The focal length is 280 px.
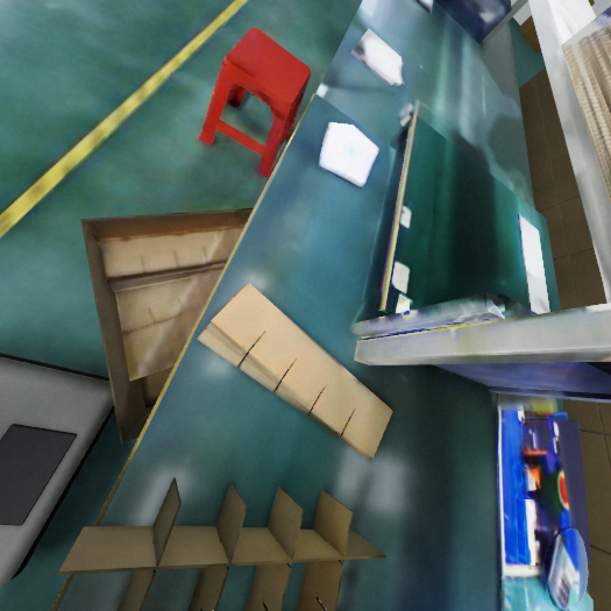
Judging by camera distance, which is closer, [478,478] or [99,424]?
[478,478]

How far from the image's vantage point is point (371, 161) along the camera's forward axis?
767 millimetres

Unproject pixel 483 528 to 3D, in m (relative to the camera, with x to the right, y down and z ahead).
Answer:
(0.449, 0.516, 0.723)

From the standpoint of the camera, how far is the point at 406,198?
2.147ft

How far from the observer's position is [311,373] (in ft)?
2.021

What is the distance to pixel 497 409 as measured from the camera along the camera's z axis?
80.7 cm

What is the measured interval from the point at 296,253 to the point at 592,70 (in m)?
0.606

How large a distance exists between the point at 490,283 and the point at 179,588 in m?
0.862

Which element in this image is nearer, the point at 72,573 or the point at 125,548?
the point at 72,573

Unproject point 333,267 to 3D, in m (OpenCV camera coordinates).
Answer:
(0.085, -0.111, 0.682)

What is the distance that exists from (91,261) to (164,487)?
54.0 centimetres

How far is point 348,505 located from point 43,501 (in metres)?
0.860

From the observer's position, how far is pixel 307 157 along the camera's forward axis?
2.309ft

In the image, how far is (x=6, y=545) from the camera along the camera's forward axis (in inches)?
38.46

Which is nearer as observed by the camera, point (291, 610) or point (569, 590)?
point (291, 610)

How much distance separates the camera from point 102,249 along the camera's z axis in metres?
0.872

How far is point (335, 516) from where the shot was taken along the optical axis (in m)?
0.546
